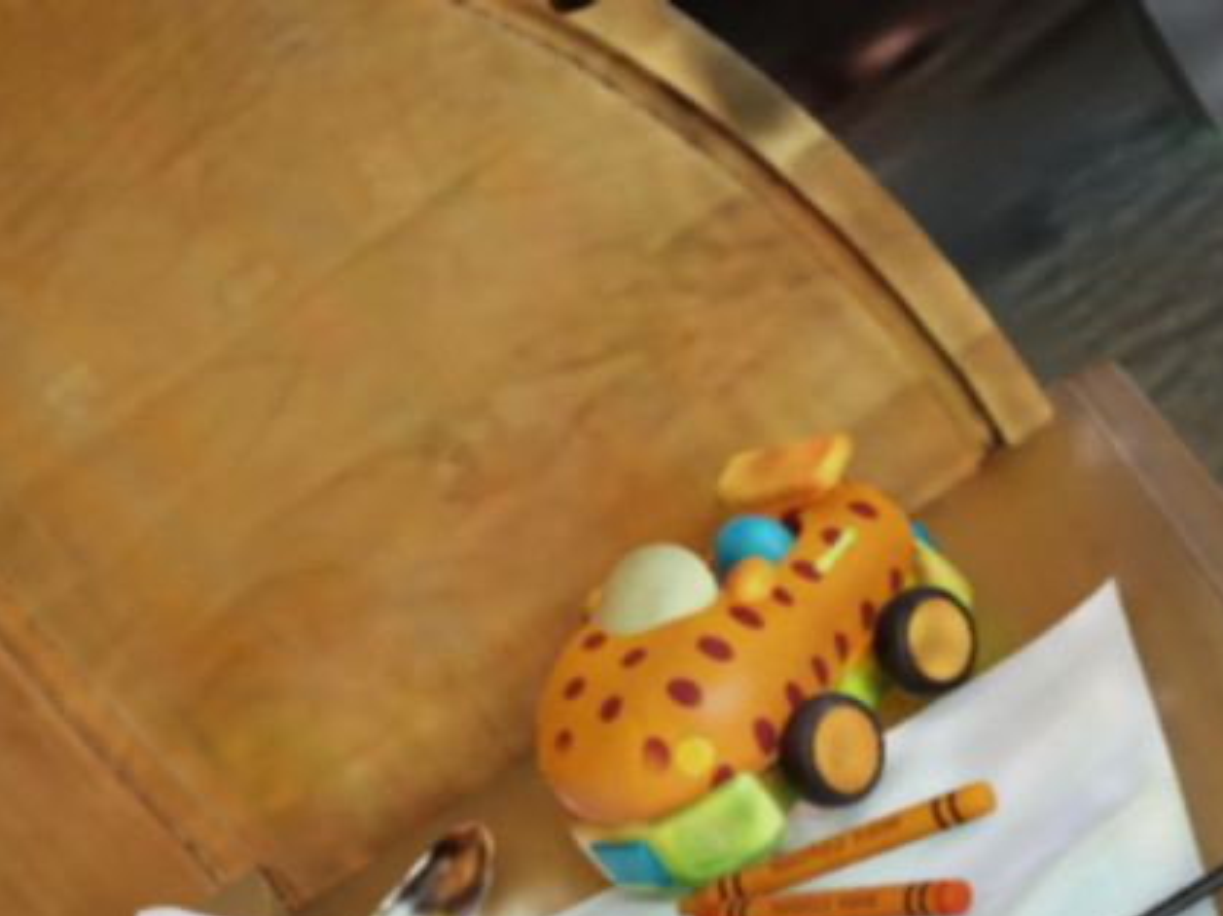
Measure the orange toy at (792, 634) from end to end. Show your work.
True size ≈ 11.7 cm
Opposite edges: (575, 834), (912, 525)
Size in pixels = sqrt((912 - 575)^2 + (834 - 525)^2) = 457 px
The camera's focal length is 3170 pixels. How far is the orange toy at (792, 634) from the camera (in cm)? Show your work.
Depth = focal length * true size / size in pixels = 3170 * 11.7 / 457 = 81.2 cm
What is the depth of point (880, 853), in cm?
74.0
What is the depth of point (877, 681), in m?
0.802
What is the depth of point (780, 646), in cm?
77.2
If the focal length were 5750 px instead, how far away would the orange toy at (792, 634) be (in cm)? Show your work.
Depth = focal length * true size / size in pixels = 5750 * 11.7 / 457 = 147.2 cm
